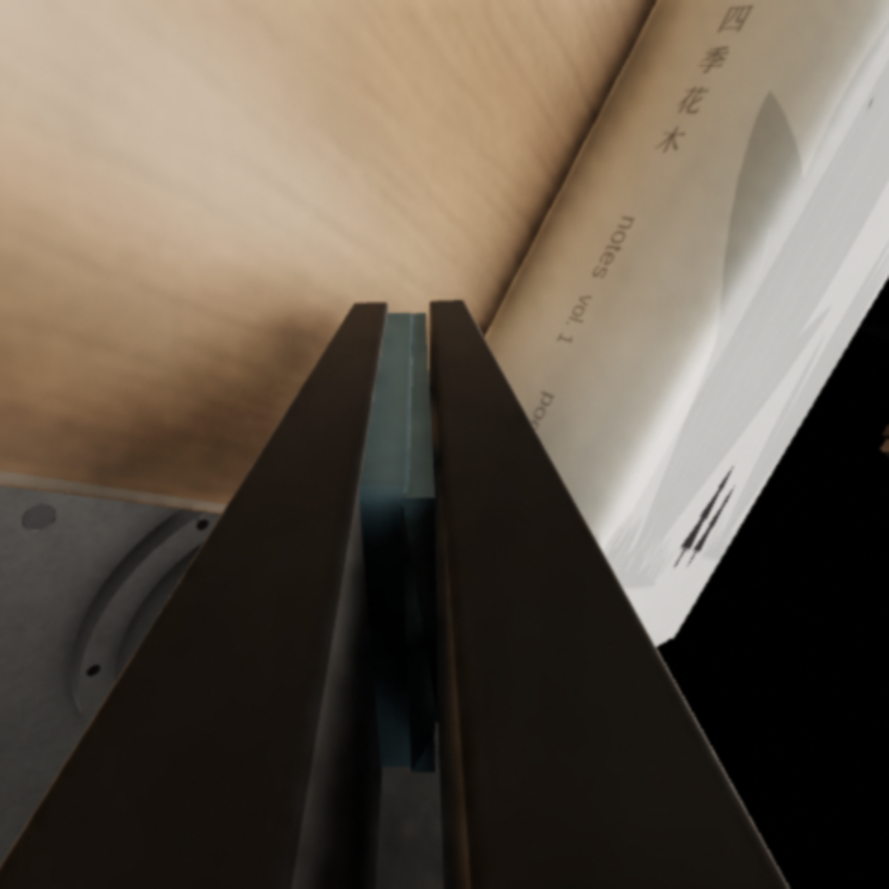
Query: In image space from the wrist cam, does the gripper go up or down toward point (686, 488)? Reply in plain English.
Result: Per the wrist feed, pointing the jaws at point (686, 488) needs a move down.
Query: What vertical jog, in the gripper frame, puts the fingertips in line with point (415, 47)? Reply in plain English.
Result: On the wrist cam picture, point (415, 47) is away from where the fingers aim, vertically, by 1.7 inches up.
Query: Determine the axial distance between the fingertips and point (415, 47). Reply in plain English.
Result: Along where the gripper points, the separation between its tips and point (415, 47) is 0.8 inches.
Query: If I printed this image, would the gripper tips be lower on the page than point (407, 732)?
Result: No.
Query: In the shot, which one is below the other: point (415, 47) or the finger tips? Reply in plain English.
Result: The finger tips appear below point (415, 47) in the shot.
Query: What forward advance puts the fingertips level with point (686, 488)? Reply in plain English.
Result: Only counting the approach direction, point (686, 488) is forward of the fingertip plane by 1.0 inches.
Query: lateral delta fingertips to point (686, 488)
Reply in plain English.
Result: To be in line with point (686, 488), the fingertips should slide 2.1 inches right.
